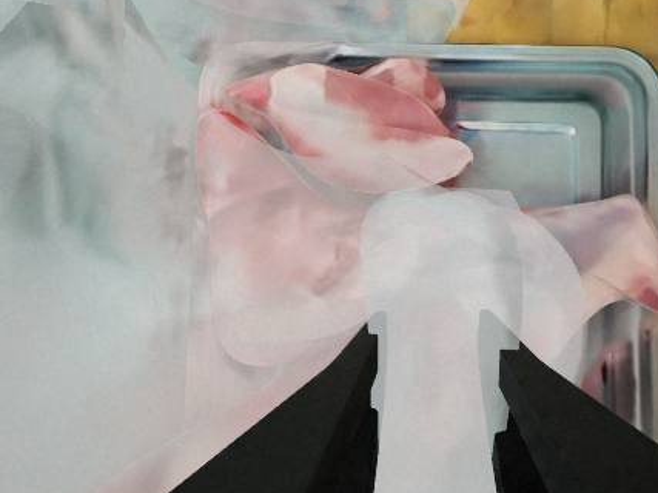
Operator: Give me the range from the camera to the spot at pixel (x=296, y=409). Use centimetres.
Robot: Roughly 6.9 cm.
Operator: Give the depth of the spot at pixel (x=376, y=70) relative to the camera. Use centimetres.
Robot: Roughly 23.9 cm.
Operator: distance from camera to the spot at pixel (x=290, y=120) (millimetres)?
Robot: Roughly 234 mm.
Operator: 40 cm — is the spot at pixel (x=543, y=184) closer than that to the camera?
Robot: Yep.
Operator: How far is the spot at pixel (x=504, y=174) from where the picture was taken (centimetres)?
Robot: Roughly 25.3 cm.
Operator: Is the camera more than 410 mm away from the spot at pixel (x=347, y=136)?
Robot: Nope.
